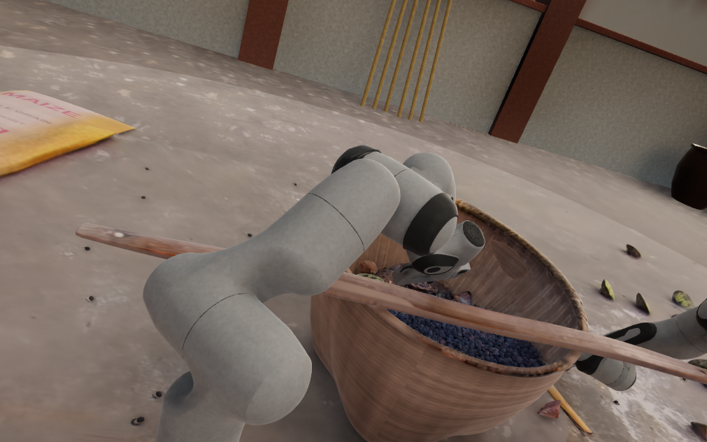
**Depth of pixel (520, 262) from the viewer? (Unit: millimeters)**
1417 millimeters

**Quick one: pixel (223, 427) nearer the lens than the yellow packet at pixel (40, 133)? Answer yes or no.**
yes

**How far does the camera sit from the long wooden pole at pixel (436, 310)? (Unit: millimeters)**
918 millimeters

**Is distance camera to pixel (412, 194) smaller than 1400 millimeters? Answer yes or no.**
yes

